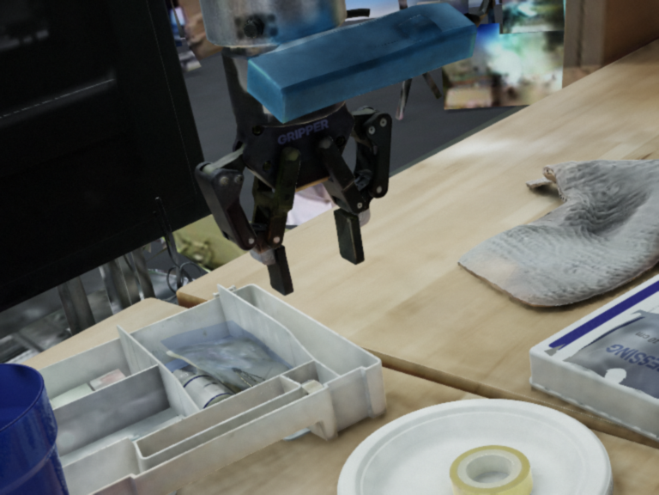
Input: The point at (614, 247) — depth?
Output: Approx. 32.4 in
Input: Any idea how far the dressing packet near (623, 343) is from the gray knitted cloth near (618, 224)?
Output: Approx. 8.9 in
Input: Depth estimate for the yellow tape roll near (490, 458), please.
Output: Approx. 22.5 in
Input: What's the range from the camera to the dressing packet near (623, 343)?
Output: Approx. 25.3 in
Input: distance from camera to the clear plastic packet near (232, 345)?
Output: Approx. 29.6 in
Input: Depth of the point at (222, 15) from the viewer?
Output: Approx. 22.6 in
